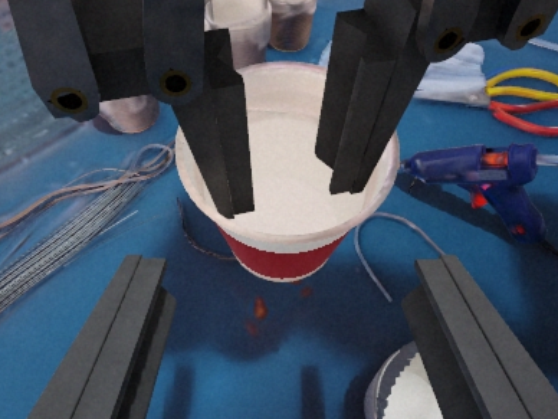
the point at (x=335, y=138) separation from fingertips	0.044 metres
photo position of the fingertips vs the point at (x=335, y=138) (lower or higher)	lower
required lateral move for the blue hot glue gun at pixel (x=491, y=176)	right
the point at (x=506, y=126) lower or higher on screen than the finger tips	higher
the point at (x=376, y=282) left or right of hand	right
